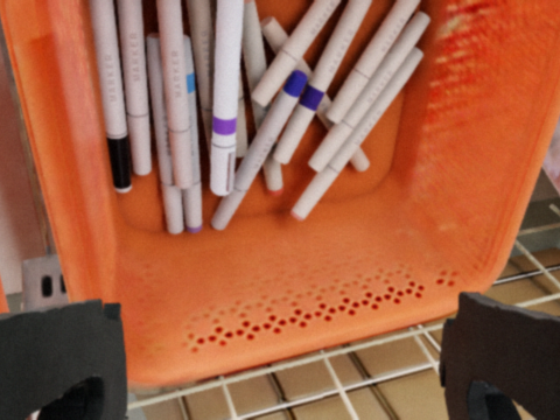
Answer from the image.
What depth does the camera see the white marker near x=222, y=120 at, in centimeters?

Estimated at 33 cm.

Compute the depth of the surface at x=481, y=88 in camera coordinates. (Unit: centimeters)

Roughly 34 cm from the viewpoint.

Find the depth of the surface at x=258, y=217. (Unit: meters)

About 0.41 m.

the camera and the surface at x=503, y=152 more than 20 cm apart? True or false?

true

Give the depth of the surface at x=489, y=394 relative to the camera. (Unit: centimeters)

Looks like 8 cm.

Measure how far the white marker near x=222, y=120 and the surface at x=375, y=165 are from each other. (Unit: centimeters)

Looks like 13 cm.

